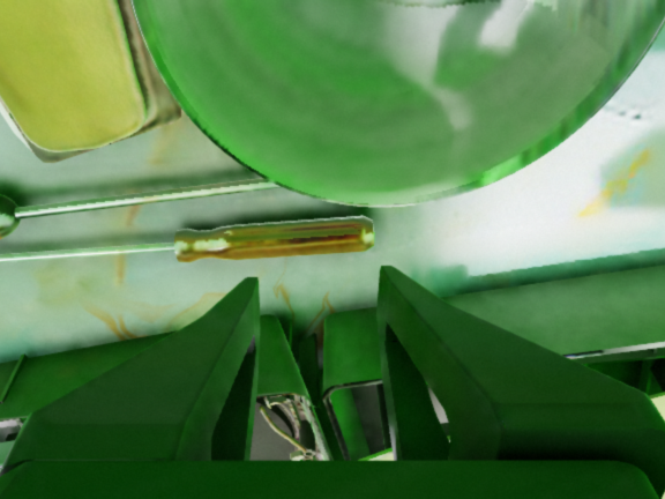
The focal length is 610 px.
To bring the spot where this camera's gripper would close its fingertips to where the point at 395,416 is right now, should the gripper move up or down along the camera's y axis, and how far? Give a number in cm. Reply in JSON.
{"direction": "down", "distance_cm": 2.3}

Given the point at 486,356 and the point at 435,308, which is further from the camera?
the point at 435,308

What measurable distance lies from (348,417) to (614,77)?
7.26 inches

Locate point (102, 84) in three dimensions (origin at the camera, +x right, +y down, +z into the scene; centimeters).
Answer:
(-6.3, -4.5, 16.4)

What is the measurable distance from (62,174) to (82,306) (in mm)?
69

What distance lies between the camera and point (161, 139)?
0.216 meters

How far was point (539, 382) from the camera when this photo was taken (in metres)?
0.074

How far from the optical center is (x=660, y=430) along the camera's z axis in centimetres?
6.6

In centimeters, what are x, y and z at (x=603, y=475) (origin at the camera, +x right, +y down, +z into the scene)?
(2.8, 2.3, 6.4)

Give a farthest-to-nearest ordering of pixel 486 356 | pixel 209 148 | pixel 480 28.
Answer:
pixel 209 148, pixel 480 28, pixel 486 356

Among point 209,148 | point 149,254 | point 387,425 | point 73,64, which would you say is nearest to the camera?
point 73,64

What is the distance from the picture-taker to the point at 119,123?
173 millimetres

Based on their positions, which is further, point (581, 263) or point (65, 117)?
point (581, 263)

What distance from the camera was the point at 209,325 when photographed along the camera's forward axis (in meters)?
0.103

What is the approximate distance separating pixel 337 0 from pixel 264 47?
0.087 ft

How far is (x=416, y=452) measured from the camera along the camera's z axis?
11.8 centimetres

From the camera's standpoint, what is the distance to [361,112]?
200 mm

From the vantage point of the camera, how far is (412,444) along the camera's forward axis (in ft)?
0.390

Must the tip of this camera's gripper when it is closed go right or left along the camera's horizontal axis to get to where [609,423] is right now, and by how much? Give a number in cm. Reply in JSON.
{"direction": "right", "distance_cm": 3.3}

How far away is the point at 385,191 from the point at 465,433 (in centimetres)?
10.5

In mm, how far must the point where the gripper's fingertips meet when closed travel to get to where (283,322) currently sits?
137

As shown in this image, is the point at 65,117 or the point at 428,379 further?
the point at 65,117

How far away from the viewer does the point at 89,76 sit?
16.2 cm

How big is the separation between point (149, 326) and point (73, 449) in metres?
0.220

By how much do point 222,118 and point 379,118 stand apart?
0.059m

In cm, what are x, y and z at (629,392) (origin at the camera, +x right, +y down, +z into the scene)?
(3.4, 1.6, 7.2)

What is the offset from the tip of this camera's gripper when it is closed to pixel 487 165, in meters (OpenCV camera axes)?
(0.047, -0.034, 0.028)
